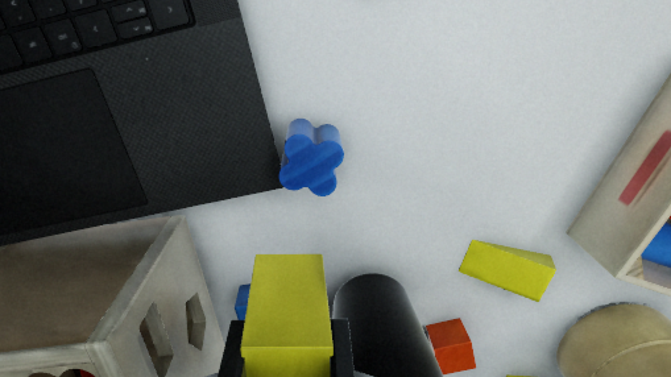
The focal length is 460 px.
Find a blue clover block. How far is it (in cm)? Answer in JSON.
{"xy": [311, 170], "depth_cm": 27.5}
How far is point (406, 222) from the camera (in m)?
0.336
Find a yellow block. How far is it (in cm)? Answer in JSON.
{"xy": [297, 376], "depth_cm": 14.5}
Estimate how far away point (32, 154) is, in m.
0.299
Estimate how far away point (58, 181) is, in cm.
30.8
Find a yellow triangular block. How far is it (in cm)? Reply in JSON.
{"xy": [492, 270], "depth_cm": 34.3}
